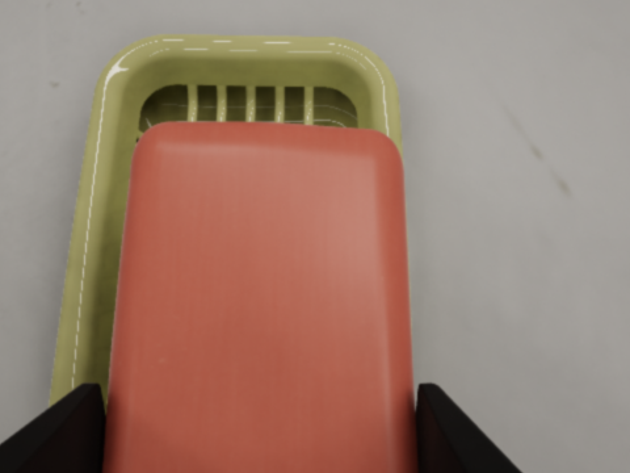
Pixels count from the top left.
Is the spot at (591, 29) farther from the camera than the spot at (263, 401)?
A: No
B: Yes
B
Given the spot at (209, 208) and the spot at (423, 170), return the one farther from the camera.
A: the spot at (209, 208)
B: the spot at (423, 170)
B
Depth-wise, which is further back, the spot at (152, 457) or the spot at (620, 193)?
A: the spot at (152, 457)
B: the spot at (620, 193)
B
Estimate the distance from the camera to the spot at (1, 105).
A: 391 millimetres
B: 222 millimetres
B
